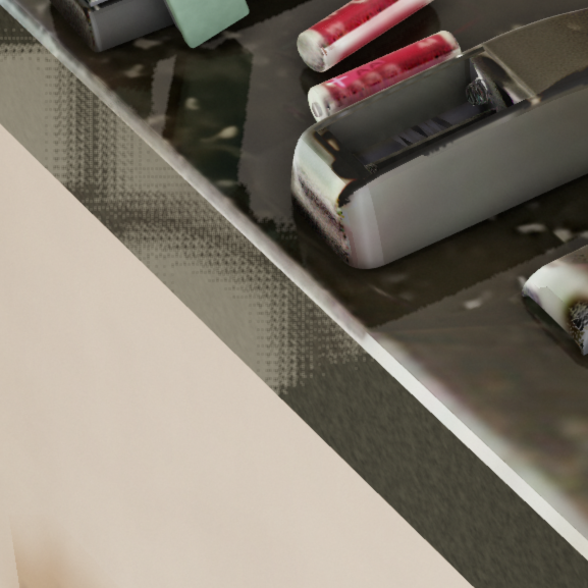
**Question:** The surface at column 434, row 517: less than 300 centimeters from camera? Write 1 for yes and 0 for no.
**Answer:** 1

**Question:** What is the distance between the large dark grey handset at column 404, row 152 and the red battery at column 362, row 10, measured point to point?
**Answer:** 8 centimeters

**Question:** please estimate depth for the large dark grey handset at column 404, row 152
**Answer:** 139 centimeters

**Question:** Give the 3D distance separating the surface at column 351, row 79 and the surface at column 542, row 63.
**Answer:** 6 centimeters

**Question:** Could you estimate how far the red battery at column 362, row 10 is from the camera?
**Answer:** 145 centimeters

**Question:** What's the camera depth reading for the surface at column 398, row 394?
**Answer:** 135 centimeters

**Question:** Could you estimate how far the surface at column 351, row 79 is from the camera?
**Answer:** 143 centimeters

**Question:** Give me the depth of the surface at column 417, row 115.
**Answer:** 141 centimeters

